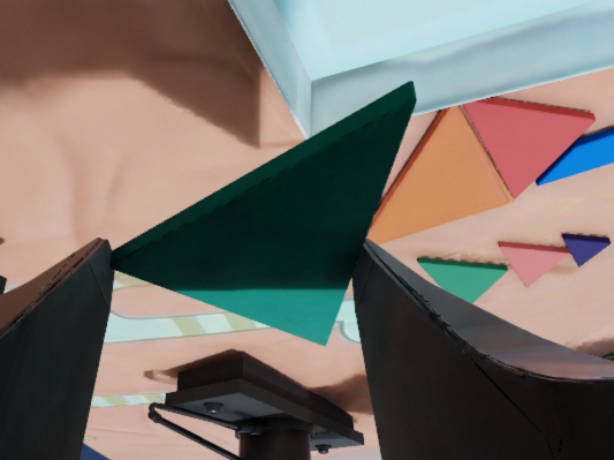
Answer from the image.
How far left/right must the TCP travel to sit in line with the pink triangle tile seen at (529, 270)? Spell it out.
one hundred seventy-five millimetres right

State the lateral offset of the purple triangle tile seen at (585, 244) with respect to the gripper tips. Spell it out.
one hundred ninety-five millimetres right

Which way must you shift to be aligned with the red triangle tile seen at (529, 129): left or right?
right

